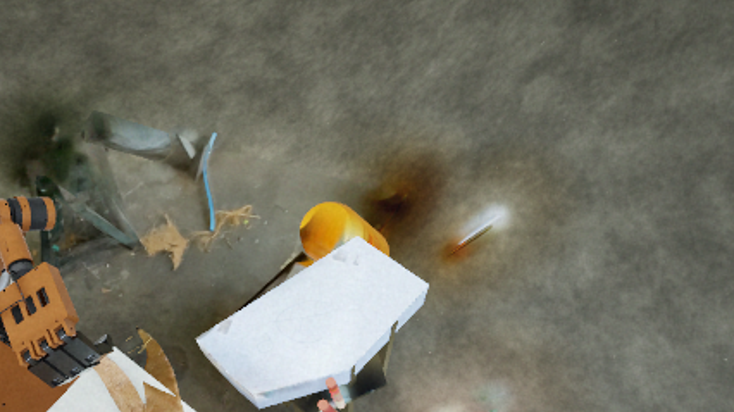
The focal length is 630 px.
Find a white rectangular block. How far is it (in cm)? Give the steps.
Pixel: (331, 307)
Edge pixels: (232, 379), (406, 269)
Apparent span = √((406 − 232)² + (379 − 269)²) = 206 px
Real span ≈ 53.7 cm
Distance from the camera = focal length × real span / apparent span = 630 × 53.7 / 206 = 164.2 cm
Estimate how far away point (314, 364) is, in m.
1.58
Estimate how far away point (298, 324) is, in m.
1.63
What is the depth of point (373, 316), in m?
1.62
